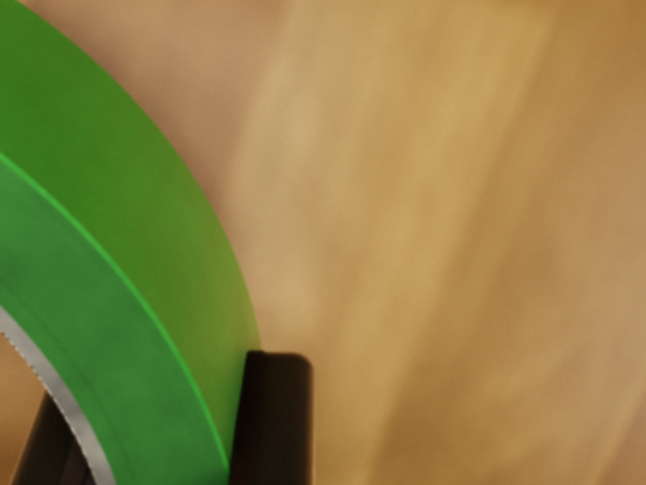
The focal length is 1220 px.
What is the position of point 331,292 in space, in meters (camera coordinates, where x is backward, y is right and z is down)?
(-0.145, 0.001, 0.006)

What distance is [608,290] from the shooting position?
0.145 meters

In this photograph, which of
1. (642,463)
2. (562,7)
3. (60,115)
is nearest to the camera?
(60,115)

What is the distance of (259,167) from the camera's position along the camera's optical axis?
0.451 feet

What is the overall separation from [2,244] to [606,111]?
7.4 centimetres

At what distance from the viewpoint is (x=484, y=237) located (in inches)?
5.57

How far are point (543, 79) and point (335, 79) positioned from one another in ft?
0.074

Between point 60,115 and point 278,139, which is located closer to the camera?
point 60,115

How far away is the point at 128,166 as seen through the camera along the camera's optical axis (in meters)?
0.098

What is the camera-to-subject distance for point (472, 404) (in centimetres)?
15.2

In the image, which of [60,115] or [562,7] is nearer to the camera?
[60,115]

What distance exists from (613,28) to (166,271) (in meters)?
0.061

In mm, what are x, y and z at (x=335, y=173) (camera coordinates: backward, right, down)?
(-138, 1, -8)

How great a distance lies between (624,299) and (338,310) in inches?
1.34

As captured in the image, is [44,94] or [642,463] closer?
[44,94]

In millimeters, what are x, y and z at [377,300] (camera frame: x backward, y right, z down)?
(-145, 7, 7)

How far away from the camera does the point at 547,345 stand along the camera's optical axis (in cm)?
14.8

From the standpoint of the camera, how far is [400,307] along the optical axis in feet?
0.478

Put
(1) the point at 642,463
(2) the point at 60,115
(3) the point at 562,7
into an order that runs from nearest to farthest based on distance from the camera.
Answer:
(2) the point at 60,115 → (3) the point at 562,7 → (1) the point at 642,463

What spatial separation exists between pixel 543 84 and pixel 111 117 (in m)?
0.053

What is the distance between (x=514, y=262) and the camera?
0.469 ft

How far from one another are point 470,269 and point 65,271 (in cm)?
6.6

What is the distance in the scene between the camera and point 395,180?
13.8 centimetres
